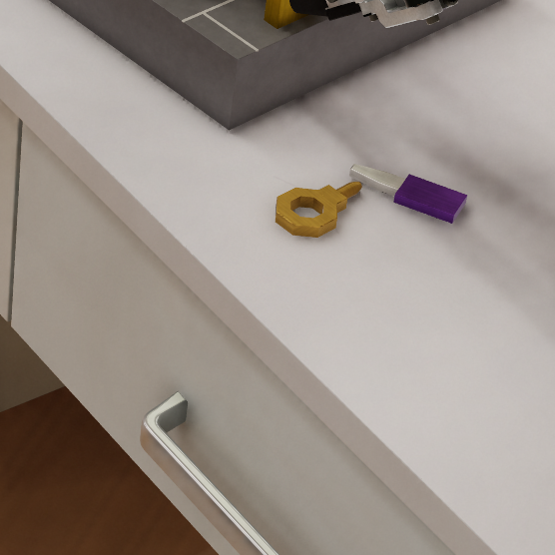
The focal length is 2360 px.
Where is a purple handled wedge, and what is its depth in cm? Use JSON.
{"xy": [430, 195], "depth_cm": 103.0}
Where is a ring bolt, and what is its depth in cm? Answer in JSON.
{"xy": [324, 203], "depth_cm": 101.3}
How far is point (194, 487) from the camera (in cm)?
99.3
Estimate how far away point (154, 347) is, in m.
1.04
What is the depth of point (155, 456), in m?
1.01
